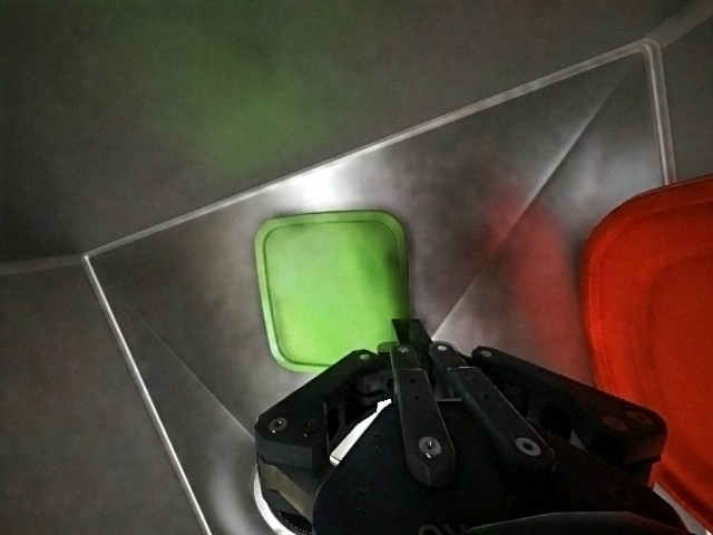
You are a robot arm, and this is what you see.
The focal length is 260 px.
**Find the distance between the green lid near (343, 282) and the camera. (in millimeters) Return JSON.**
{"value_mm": 166}

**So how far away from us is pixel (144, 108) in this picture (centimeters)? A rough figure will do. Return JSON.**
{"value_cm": 7}

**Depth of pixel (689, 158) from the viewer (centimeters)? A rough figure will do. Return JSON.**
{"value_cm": 12}

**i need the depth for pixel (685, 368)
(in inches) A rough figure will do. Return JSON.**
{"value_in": 4}

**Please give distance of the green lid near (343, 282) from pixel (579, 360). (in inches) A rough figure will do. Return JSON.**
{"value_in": 6}

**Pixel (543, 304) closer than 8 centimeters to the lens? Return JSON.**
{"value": false}

